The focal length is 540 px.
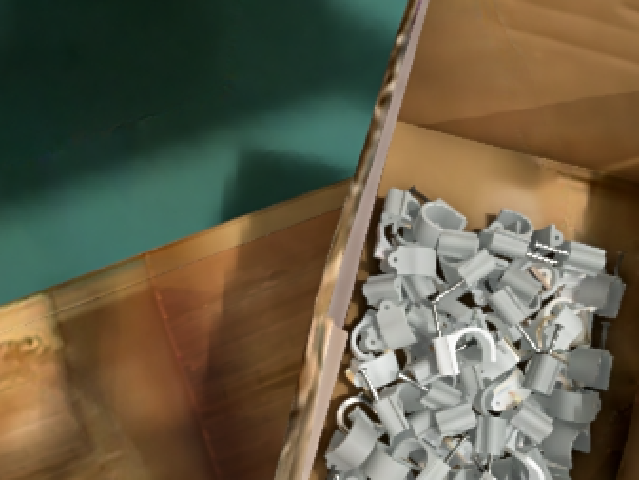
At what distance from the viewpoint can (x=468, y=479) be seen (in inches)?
8.15

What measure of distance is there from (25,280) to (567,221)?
0.340 meters

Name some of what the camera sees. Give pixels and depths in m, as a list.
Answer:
- white clips (554, 374): 0.214 m

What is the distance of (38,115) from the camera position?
1.320ft

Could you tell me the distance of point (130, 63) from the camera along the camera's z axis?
0.409m

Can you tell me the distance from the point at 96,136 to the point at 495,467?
0.334m

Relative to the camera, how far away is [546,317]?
0.228 m

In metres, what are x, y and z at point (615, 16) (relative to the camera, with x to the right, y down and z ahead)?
(0.091, -0.065, 0.174)

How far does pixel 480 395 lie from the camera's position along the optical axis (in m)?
0.225

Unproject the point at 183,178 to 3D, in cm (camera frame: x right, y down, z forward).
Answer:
(-9.1, -3.6, 39.1)

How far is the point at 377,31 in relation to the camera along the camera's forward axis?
1.350 ft

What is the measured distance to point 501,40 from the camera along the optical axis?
0.195m

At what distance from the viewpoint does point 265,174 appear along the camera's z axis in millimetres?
390
